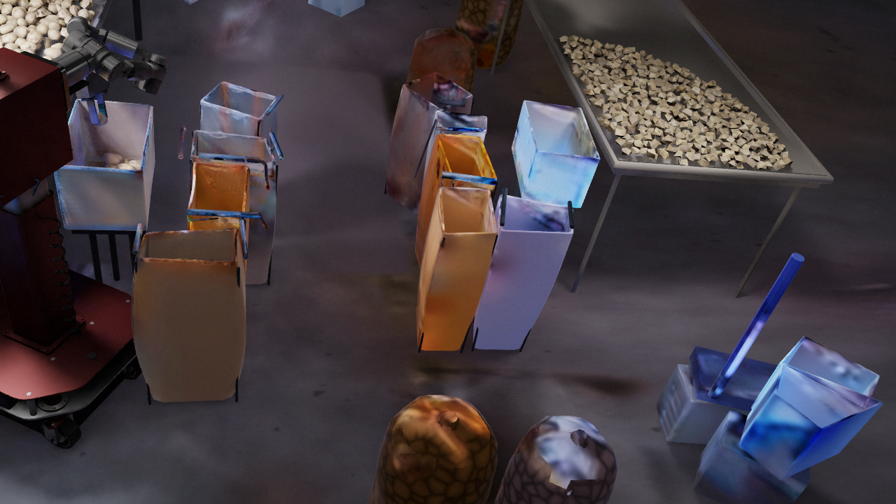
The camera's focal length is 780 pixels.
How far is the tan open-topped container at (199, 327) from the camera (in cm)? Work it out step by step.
Physical span ≈ 34.1 cm
Opposite edges: (131, 311), (245, 311)
Span in pixels = 245 - 131 = 114 px
Distance from the camera = focal length · physical span / span in pixels = 780 · 34.1 / 114 = 233.3 cm
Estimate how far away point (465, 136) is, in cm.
324.8
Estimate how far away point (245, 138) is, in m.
2.976
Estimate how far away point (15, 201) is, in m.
2.101
